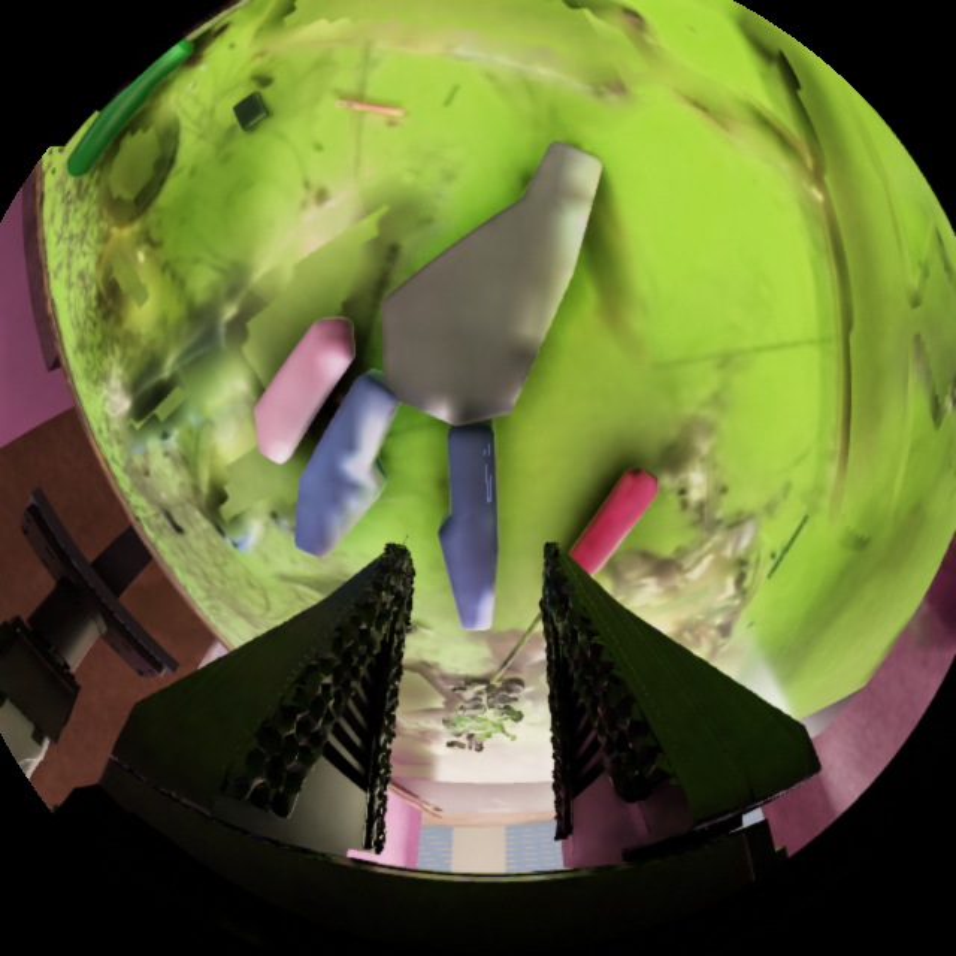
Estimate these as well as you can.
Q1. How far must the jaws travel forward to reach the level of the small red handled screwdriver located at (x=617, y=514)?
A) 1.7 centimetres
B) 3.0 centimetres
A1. B)

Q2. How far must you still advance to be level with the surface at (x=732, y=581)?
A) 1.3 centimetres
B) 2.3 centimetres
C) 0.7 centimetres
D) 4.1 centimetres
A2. D)

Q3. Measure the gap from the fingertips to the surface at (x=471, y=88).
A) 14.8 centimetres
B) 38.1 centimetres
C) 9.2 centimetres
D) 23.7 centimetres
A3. A)

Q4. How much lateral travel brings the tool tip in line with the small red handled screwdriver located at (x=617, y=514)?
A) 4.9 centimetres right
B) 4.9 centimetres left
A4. A)

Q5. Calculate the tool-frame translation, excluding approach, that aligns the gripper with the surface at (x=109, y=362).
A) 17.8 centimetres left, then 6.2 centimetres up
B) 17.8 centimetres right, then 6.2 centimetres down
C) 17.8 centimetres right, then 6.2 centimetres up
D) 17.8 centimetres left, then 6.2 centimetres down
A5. A)

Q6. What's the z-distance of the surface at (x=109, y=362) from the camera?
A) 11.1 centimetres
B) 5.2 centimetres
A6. A)

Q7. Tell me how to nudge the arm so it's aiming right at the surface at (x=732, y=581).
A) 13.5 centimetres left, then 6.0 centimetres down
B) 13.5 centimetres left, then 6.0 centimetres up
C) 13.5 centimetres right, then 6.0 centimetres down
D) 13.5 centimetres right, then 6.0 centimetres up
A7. C)

